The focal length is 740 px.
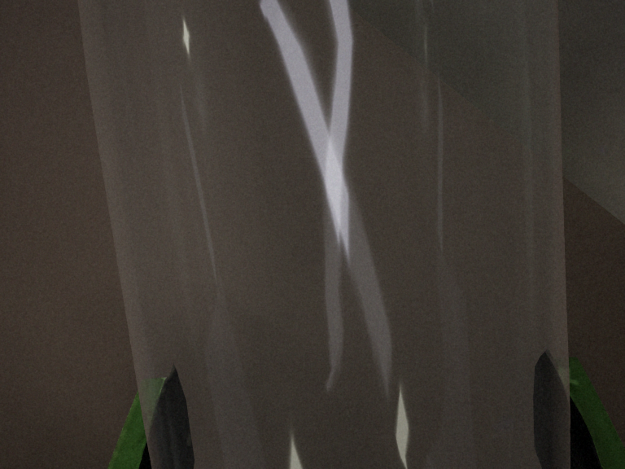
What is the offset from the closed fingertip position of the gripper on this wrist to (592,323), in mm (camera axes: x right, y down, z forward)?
(64, -9, 35)

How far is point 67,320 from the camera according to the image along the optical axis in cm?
20.2

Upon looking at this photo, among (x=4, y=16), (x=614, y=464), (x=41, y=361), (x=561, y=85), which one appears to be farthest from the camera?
(x=561, y=85)

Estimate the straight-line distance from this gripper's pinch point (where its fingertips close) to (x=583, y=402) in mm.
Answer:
49

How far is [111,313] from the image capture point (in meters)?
0.201

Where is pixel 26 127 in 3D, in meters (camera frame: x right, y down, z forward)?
(-0.074, -0.028, 0.190)

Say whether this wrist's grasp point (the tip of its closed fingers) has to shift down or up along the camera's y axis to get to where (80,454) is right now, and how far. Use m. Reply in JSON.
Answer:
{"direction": "down", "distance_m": 0.031}

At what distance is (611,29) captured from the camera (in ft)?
3.350

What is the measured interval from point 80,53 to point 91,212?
41 mm

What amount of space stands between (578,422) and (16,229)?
0.484 feet

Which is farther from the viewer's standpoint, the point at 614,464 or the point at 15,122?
the point at 15,122

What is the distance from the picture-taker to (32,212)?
19.5 centimetres

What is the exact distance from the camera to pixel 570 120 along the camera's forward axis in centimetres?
105.2

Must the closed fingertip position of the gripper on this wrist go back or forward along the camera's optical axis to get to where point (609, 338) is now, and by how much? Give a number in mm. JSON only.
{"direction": "forward", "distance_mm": 36}

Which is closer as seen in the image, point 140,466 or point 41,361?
point 140,466

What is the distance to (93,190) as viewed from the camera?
19.3cm

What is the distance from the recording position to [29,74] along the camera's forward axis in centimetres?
18.7

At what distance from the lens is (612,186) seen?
1071 mm

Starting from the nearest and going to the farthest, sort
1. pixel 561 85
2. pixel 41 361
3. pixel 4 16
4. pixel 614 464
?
pixel 614 464 → pixel 4 16 → pixel 41 361 → pixel 561 85

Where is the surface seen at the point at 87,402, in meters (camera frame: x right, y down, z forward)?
(-0.063, 0.047, 0.207)

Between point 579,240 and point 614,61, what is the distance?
0.944 metres

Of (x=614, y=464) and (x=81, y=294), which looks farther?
(x=81, y=294)

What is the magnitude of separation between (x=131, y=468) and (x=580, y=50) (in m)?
1.034

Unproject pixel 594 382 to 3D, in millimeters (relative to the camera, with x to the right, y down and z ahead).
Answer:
(76, 40, 199)

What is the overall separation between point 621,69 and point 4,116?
1.007 meters

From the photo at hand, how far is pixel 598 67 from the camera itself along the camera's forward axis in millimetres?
1034
